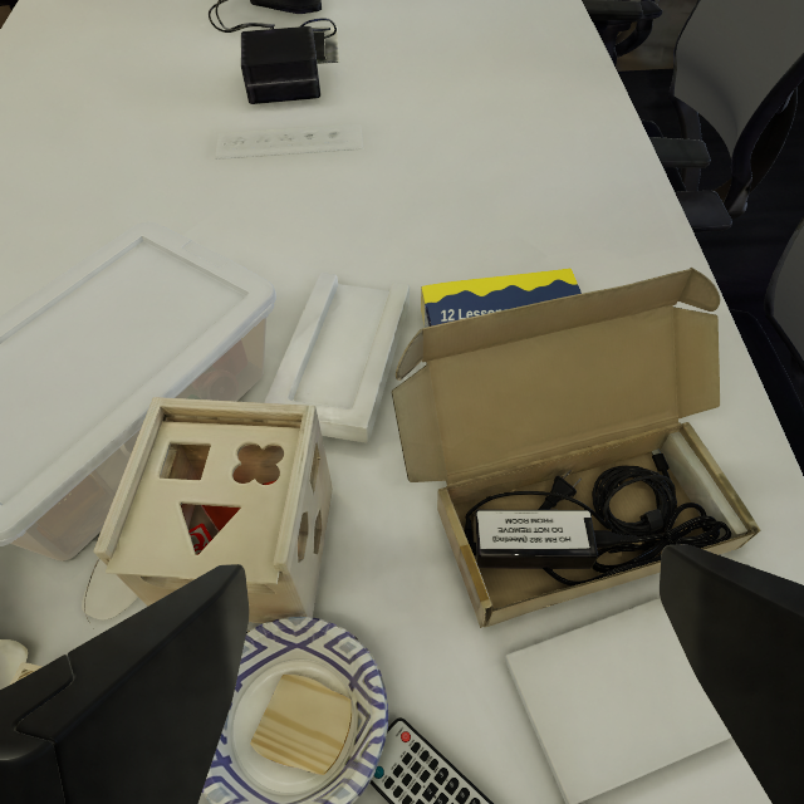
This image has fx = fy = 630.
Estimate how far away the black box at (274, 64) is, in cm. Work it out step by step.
Real span ≈ 12.2 cm
Edge pixels: (241, 68), (316, 61)
Apparent span = √((316 - 241)² + (68 - 61)²) = 75 px
Depth = focal length · real span / apparent span = 630 · 12.2 / 75 = 102.5 cm
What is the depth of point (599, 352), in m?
0.586
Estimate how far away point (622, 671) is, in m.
0.519
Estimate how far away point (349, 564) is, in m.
0.590
